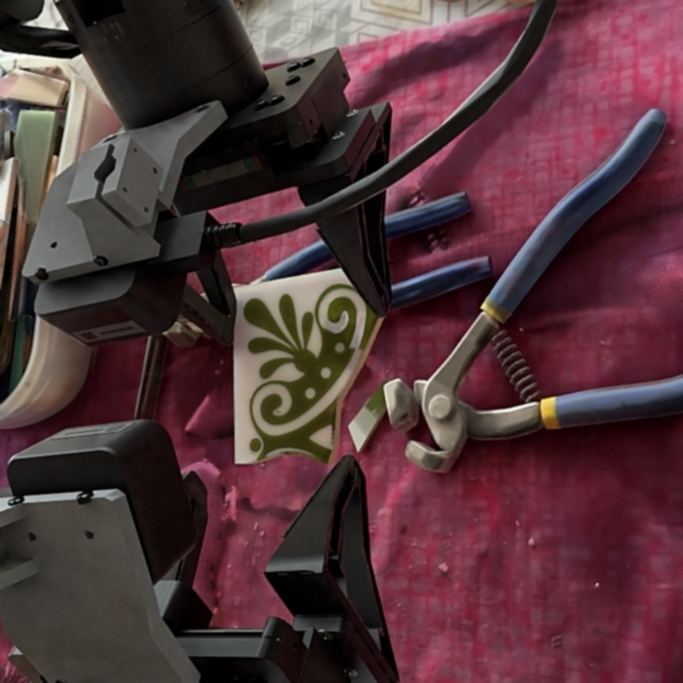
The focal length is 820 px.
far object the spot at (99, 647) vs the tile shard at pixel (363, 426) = the tile shard at pixel (363, 426)
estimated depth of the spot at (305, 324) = 36.2 cm
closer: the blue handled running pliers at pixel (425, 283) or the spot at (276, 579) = the spot at (276, 579)
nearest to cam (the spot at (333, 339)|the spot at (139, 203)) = the spot at (139, 203)
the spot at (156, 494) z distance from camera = 22.2 cm
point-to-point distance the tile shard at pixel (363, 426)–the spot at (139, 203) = 22.9 cm
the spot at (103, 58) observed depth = 27.8 cm
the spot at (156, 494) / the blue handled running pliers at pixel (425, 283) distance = 22.7 cm
